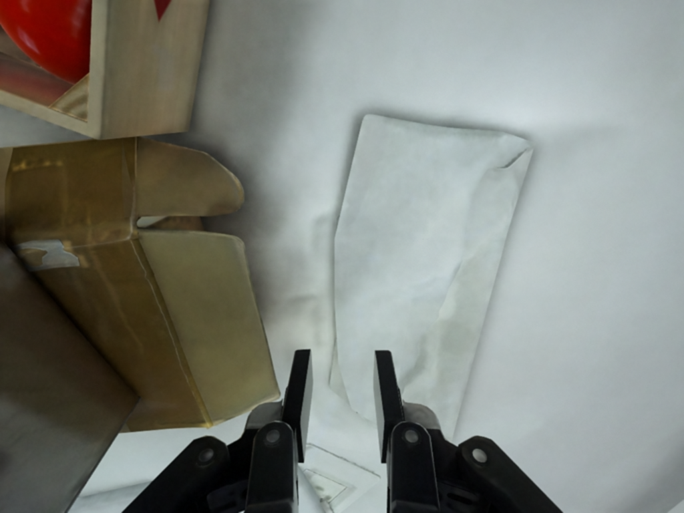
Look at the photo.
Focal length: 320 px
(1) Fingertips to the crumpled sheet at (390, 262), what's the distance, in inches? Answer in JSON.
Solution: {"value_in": 2.5}
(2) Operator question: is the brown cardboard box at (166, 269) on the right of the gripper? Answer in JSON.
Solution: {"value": false}
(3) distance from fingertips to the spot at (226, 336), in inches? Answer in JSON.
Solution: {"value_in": 2.2}
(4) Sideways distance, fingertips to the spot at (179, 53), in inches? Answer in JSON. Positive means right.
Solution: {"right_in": -2.6}
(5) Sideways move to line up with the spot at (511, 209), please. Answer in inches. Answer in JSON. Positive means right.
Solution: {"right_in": 3.5}
